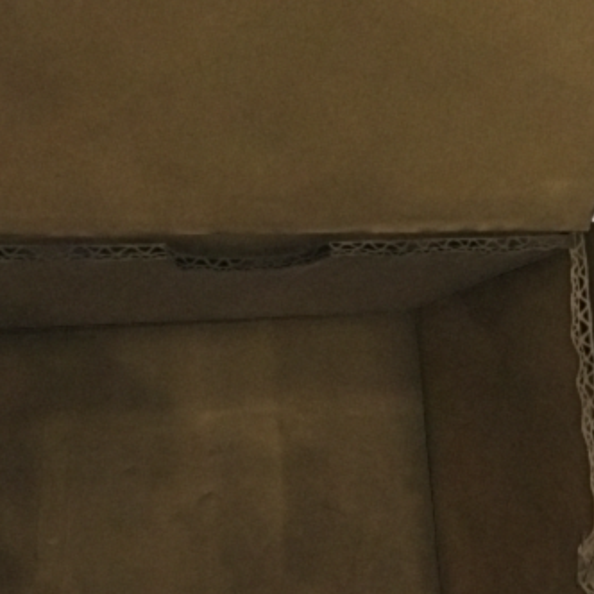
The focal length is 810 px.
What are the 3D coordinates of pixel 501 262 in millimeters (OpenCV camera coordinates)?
(72, -12, 279)

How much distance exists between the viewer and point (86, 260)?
8.82 inches

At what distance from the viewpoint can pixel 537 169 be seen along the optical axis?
23.7 cm

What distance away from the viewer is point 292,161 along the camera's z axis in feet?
0.718

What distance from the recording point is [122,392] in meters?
0.365

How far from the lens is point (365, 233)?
0.818 feet

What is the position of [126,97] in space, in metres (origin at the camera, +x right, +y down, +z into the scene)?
(-0.040, -0.047, 0.197)

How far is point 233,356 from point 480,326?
0.117m

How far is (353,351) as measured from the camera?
0.391 metres

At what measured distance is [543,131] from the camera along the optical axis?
0.227 meters

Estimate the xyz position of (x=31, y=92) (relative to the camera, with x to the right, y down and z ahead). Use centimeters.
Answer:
(-6.0, -4.7, 19.2)

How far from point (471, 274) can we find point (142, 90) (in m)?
0.154

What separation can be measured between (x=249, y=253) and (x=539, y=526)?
14.4 centimetres

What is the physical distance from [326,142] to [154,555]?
219 millimetres

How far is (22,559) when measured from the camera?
344 mm

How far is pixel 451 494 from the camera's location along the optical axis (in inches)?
14.35
